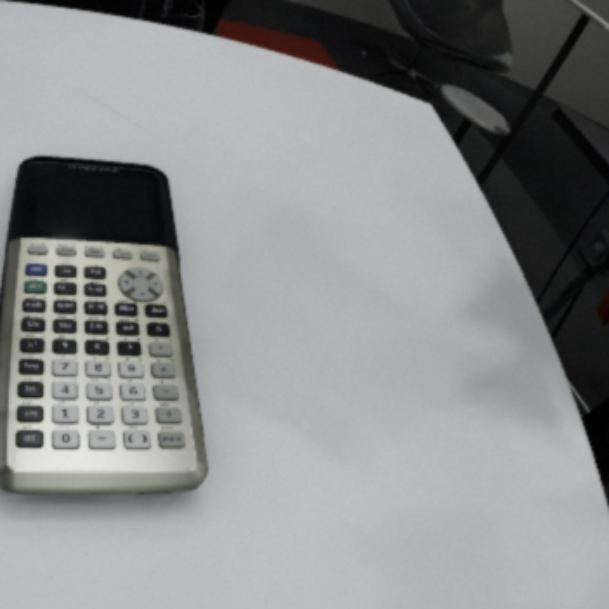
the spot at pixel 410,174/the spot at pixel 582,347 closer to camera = The spot at pixel 410,174.
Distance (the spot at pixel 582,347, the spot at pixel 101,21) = 186.3 cm.
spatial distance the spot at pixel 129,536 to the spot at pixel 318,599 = 8.1 cm.
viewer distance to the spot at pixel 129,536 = 19.0 cm.
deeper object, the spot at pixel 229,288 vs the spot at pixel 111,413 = The spot at pixel 229,288.
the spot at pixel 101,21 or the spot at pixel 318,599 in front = The spot at pixel 318,599.
